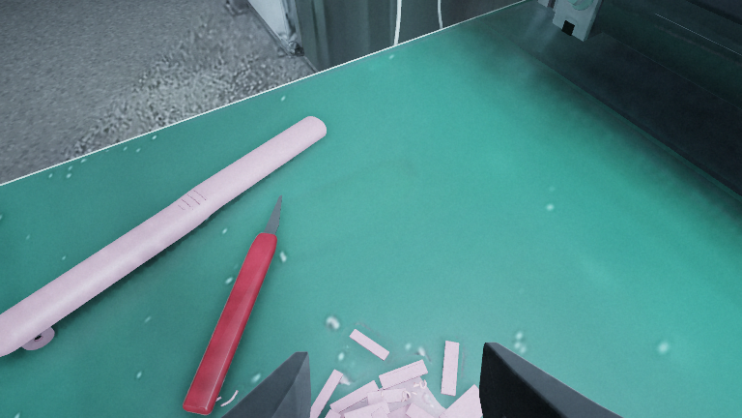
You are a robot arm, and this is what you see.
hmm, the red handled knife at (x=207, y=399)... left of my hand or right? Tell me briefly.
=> Left!
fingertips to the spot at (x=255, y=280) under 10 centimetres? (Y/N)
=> N
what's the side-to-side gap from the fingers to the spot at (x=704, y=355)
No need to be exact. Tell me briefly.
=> I'd say 19 centimetres right.
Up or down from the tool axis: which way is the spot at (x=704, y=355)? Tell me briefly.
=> You'd move down.
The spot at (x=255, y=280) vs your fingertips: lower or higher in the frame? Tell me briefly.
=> The spot at (x=255, y=280) is higher in the frame.
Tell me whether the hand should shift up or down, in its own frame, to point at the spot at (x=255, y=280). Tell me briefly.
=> It's down in the gripper's frame.
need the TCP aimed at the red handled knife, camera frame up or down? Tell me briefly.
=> I'd say down.
